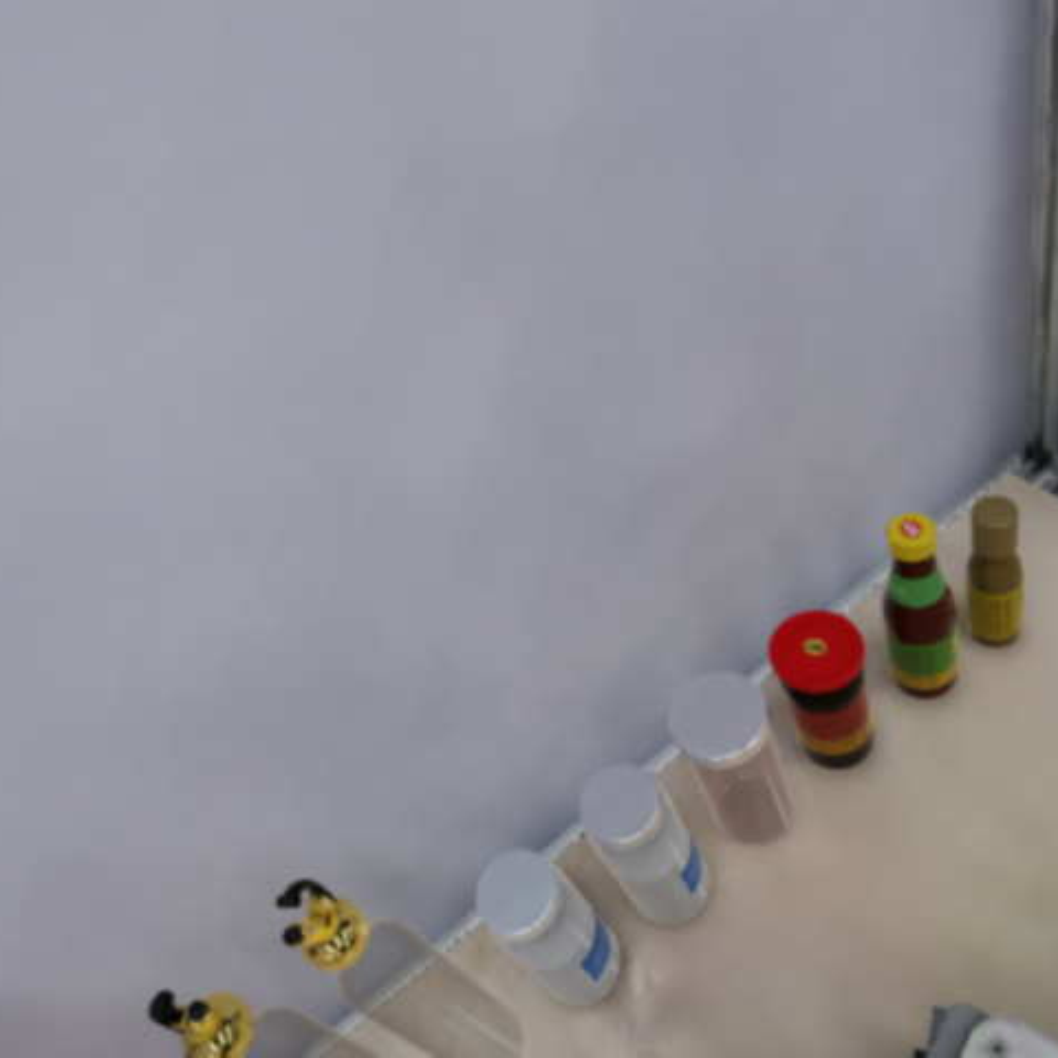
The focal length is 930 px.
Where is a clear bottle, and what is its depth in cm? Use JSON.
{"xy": [402, 975], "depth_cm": 55.1}
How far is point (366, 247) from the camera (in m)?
0.47
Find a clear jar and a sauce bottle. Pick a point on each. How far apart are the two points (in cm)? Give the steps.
Clear jar: pixel (558, 955), depth ≈ 62.1 cm
Sauce bottle: pixel (929, 602), depth ≈ 66.6 cm
Difference across the image ≈ 35.5 cm
Depth difference = 66.6 − 62.1 = 4.5 cm
Distance = √(difference across the image² + depth difference²) = √(35.5² + 4.5²) = 35.8 cm
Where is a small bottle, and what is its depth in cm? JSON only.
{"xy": [992, 596], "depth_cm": 70.8}
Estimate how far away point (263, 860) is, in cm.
64.2
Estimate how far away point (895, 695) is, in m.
0.76
